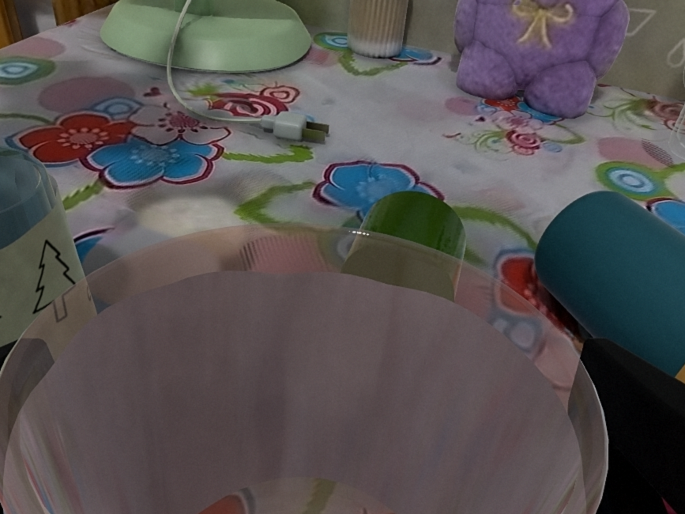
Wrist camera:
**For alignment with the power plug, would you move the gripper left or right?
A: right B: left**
B: left

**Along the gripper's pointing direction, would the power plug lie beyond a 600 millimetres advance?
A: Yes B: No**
B: No

